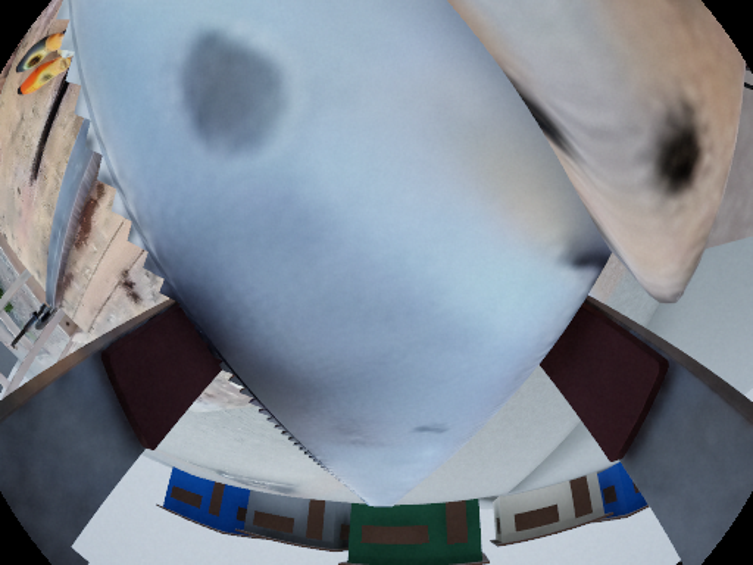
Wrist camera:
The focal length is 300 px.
1. how far sideways is the grey metal bar located at <72, 200> from the tool tip
A. left by 38 cm
B. right by 38 cm
A
2. In the wrist camera, up or down from the end effector centerline, how far is the grey metal bar located at <72, 200>?
A. down by 7 cm
B. up by 7 cm
B
3. Still short of the grey metal bar located at <72, 200> after the jaws advance 9 cm straight ahead?
A. No
B. Yes
B
